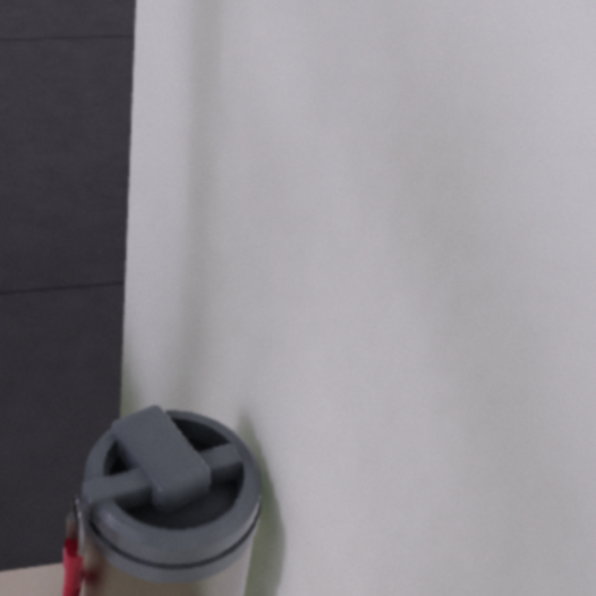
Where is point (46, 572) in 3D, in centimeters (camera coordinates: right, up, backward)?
(-13.7, -14.9, -59.4)

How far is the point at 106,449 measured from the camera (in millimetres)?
481

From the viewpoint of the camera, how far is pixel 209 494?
0.482m

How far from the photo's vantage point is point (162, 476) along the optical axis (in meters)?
0.467

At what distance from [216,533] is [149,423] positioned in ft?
0.201

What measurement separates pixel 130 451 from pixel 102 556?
0.046m

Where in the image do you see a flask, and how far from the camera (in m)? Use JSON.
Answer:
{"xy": [133, 557], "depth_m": 0.458}

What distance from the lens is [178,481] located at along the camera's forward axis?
0.467 m

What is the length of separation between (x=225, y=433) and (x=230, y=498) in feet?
0.100

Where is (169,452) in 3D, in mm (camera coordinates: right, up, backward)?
(-56, -67, -478)

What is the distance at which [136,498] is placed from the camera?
468 mm

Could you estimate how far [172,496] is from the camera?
46.6 cm

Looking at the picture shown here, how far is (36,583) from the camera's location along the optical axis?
0.588 meters

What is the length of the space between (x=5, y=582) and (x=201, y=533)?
0.605 feet

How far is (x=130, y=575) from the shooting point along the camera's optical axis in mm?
466
